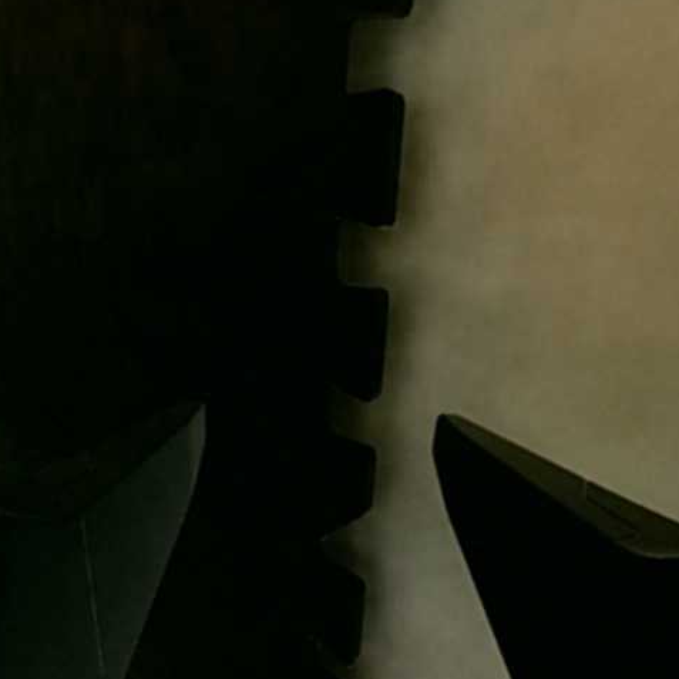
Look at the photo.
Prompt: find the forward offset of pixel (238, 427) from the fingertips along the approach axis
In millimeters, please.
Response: 83 mm

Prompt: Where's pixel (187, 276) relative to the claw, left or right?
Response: left

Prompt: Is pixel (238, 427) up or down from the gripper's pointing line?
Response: down

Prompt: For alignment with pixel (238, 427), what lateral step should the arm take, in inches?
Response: left: 1.2 in

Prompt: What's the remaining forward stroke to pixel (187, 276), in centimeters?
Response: 10.8 cm

